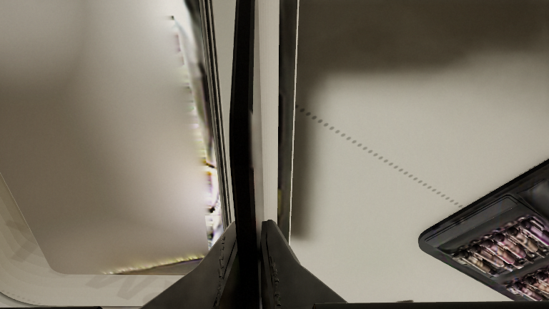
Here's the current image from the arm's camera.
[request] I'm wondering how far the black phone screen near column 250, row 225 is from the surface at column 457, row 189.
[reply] The straight-line distance between the surface at column 457, row 189 and the black phone screen near column 250, row 225 is 151 millimeters.
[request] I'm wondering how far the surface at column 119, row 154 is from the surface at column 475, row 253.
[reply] The straight-line distance between the surface at column 475, row 253 and the surface at column 119, row 154 is 165 millimeters.
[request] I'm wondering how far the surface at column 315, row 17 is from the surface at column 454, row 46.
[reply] The straight-line distance between the surface at column 454, row 46 and the surface at column 315, row 17 is 46 millimeters.
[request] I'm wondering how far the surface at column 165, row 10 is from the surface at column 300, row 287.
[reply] The straight-line distance between the surface at column 300, row 287 and the surface at column 165, row 10 is 83 millimeters.
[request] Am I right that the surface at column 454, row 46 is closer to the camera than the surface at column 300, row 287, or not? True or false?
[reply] False.
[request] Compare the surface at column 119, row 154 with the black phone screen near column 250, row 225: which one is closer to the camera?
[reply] The nearer to the camera, of the surface at column 119, row 154 and the black phone screen near column 250, row 225, is the black phone screen near column 250, row 225.
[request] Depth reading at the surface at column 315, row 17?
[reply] From the lens, the surface at column 315, row 17 is about 181 millimeters away.
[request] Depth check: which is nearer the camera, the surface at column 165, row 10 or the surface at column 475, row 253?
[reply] The nearer to the camera, of the surface at column 165, row 10 and the surface at column 475, row 253, is the surface at column 165, row 10.
